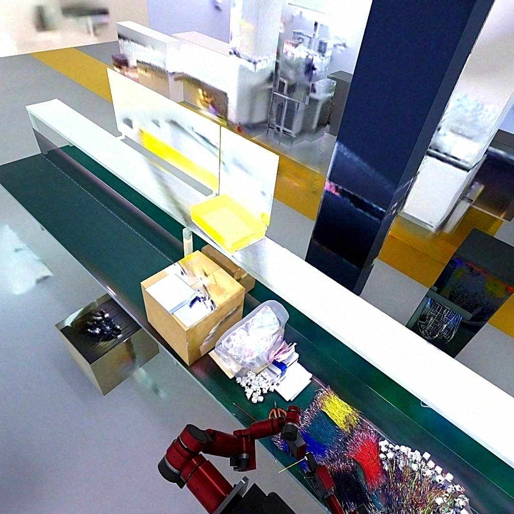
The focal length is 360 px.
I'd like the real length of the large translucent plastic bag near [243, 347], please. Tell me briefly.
Roughly 1.4ft at its longest.

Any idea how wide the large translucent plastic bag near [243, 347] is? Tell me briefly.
Close to 0.8ft.

